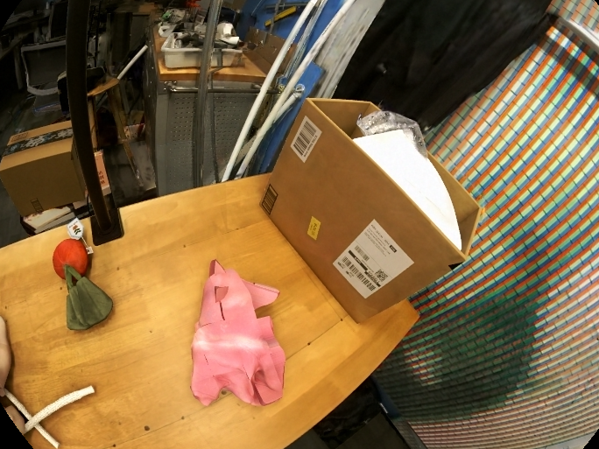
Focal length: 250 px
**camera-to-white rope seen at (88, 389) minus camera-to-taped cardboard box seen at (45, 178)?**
-304 mm.

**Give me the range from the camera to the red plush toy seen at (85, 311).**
289 mm.

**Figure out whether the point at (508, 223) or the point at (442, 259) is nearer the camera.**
The point at (442, 259).

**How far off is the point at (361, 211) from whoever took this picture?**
414 mm.

